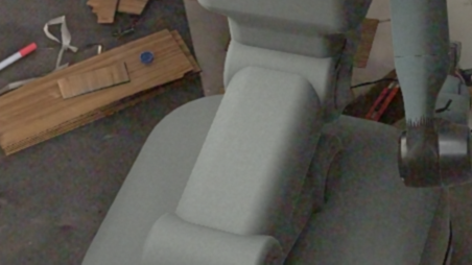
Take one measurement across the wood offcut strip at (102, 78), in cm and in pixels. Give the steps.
Physical size: about 15.5 cm
Edges: (60, 90), (128, 72)
Size in the image = sqrt((128 - 60)^2 + (90 - 72)^2) = 70 px
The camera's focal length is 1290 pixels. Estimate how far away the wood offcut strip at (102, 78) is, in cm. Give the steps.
Distance = focal length * physical size / size in the image = 1290 * 15.5 / 70 = 285.6 cm
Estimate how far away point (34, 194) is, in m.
2.69
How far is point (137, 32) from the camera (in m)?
3.02
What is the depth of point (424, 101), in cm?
196.8
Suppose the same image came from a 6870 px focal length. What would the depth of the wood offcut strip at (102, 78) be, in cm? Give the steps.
Distance = focal length * physical size / size in the image = 6870 * 15.5 / 70 = 1521.2 cm
